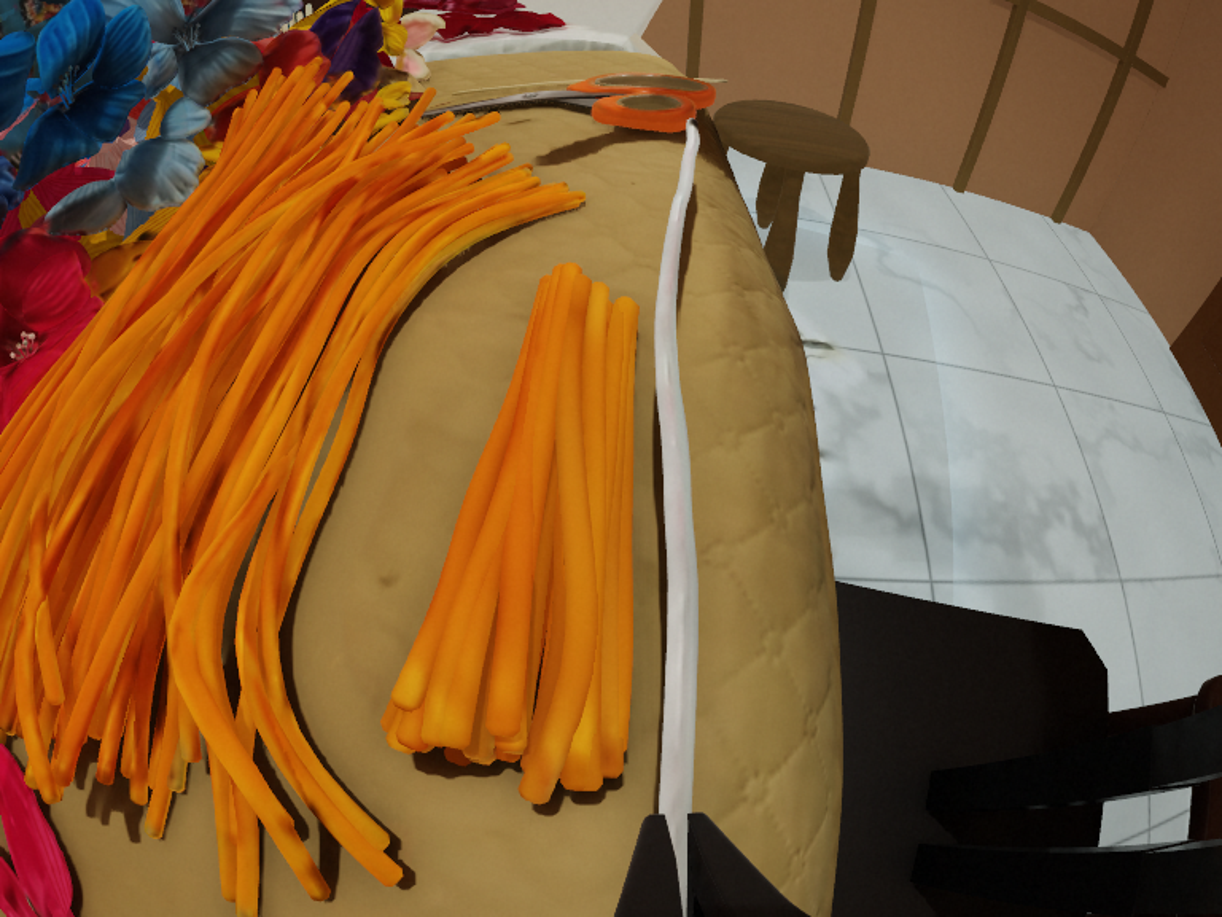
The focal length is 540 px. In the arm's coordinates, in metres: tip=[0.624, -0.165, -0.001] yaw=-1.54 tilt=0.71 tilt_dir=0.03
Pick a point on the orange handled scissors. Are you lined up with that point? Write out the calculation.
Orange handled scissors: pixel (677, 97)
Going straight down, the gripper lands at: (659, 823)
Error right in the image ≈ 0.032 m
Error up in the image ≈ 0.358 m
Image right, in the arm's axes = (cos(yaw), sin(yaw)) = (cos(-1.54), sin(-1.54)) = (0.031, -1.000)
Image up, in the arm's axes = (-sin(yaw), cos(yaw)) = (1.000, 0.031)
Move = error right · image right + error up · image up = 0.032 · (0.031, -1.000) + 0.358 · (1.000, 0.031) = (0.359, -0.021) m
Target = tip + move = (0.624, -0.165) + (0.359, -0.021) = (0.983, -0.186) m
Distance to move = √(0.359² + (-0.021)²) = 0.360 m
Lined up (within 0.02 m)? 0.360 ≥ 0.02, so no
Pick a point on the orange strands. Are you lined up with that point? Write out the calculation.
Orange strands: pixel (7, 559)
Going straight down, the gripper lands at: (659, 823)
Error right in the image ≈ -0.175 m
Error up in the image ≈ 0.032 m
Image right, in the arm's axes = (cos(yaw), sin(yaw)) = (cos(-1.54), sin(-1.54)) = (0.031, -1.000)
Image up, in the arm's axes = (-sin(yaw), cos(yaw)) = (1.000, 0.031)
Move = error right · image right + error up · image up = -0.175 · (0.031, -1.000) + 0.032 · (1.000, 0.031) = (0.027, 0.176) m
Target = tip + move = (0.624, -0.165) + (0.027, 0.176) = (0.651, 0.011) m
Distance to move = √(0.027² + 0.176²) = 0.178 m
Lined up (within 0.02 m)? 0.178 ≥ 0.02, so no
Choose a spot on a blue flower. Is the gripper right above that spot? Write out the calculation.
Blue flower: pixel (116, 94)
Going straight down, the gripper lands at: (659, 823)
Error right in the image ≈ -0.245 m
Error up in the image ≈ 0.234 m
Image right, in the arm's axes = (cos(yaw), sin(yaw)) = (cos(-1.54), sin(-1.54)) = (0.031, -1.000)
Image up, in the arm's axes = (-sin(yaw), cos(yaw)) = (1.000, 0.031)
Move = error right · image right + error up · image up = -0.245 · (0.031, -1.000) + 0.234 · (1.000, 0.031) = (0.226, 0.252) m
Target = tip + move = (0.624, -0.165) + (0.226, 0.252) = (0.850, 0.087) m
Distance to move = √(0.226² + 0.252²) = 0.338 m
Lined up (within 0.02 m)? 0.338 ≥ 0.02, so no
